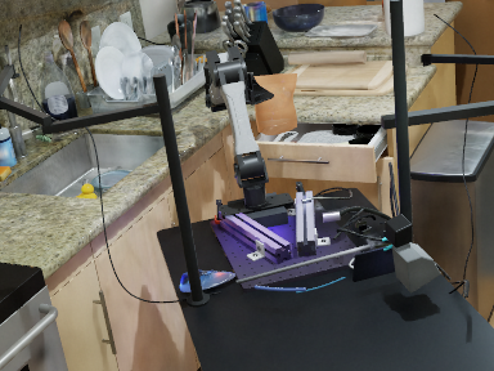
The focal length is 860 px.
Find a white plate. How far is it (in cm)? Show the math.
Pixel: (109, 58)
Edges: (109, 46), (111, 97)
Size in pixels = sqrt((111 - 109)^2 + (97 - 46)^2) = 51 px
Actual size: about 18.9 cm
Depth = focal length * actual size / size in pixels = 860 * 18.9 / 51 = 318.7 cm
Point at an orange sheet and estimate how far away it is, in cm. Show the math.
Pixel: (283, 112)
Edges: (275, 75), (275, 135)
Size in pixels = 135 - 75 = 60 px
Actual size: about 19.1 cm
Depth = focal length * actual size / size in pixels = 860 * 19.1 / 60 = 273.8 cm
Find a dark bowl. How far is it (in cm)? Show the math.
Pixel: (290, 22)
Edges: (272, 18), (322, 18)
Size in pixels = 322 - 272 = 50 px
Actual size: about 19.3 cm
Depth = focal length * actual size / size in pixels = 860 * 19.3 / 50 = 332.0 cm
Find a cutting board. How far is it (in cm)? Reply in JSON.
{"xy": [305, 79], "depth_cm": 301.7}
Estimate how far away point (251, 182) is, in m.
2.313
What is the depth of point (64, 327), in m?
2.188
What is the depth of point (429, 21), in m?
3.191
